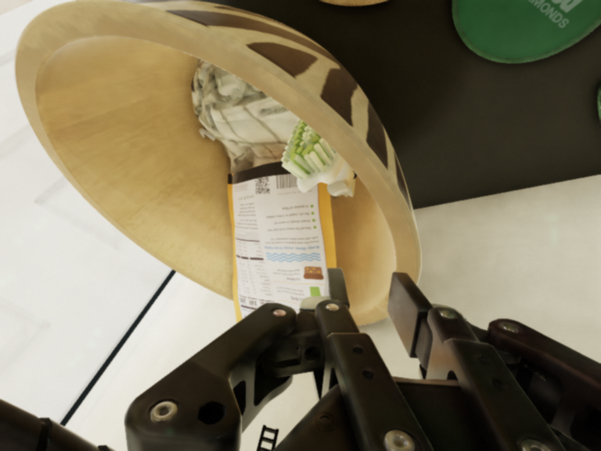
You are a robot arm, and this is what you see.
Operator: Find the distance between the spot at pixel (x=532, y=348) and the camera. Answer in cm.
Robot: 9.9 cm
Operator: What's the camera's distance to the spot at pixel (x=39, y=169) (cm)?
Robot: 75.4 cm
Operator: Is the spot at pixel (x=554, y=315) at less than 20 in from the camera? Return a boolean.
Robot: True
